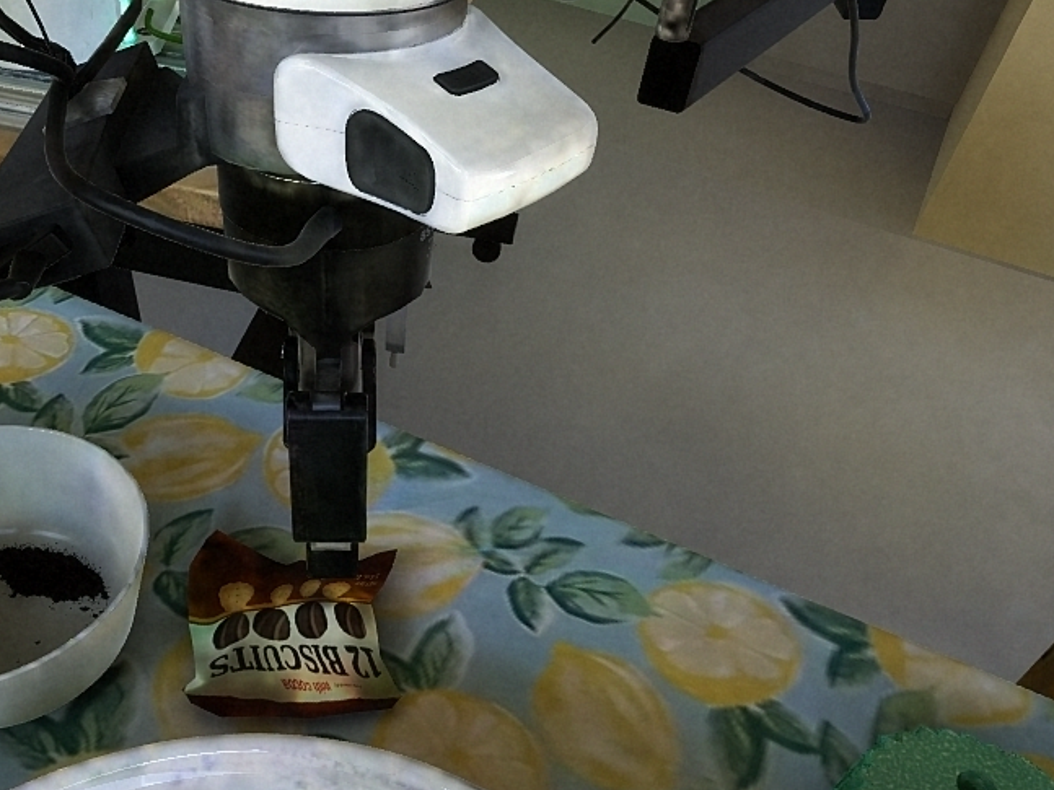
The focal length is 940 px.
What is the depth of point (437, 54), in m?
0.268
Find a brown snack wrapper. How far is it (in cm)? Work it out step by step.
Position in the image: (315, 645)
Edge pixels: (189, 621), (375, 630)
Size in pixels = √((375 − 189)² + (630 − 621)²) = 186 px
True size ≈ 8.7 cm
Distance from the camera = focal length × true size ÷ size in pixels = 940 × 8.7 ÷ 186 = 44.0 cm
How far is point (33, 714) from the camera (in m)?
0.397
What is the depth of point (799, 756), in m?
0.428
